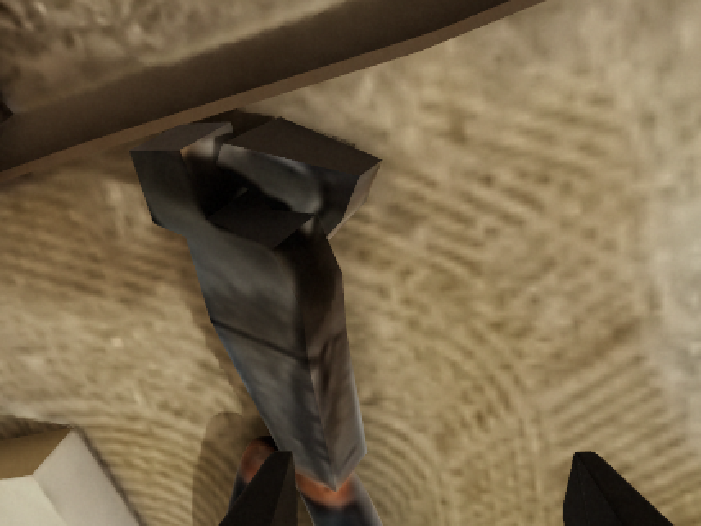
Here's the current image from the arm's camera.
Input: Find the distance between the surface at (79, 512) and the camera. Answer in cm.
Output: 22 centimetres
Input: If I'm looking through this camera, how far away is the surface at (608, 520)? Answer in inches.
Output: 3 inches
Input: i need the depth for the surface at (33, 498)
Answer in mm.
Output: 210 millimetres
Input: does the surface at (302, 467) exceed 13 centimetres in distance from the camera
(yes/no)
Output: yes
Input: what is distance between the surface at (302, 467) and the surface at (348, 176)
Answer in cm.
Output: 9 centimetres
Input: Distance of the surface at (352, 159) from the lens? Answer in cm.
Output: 14 centimetres
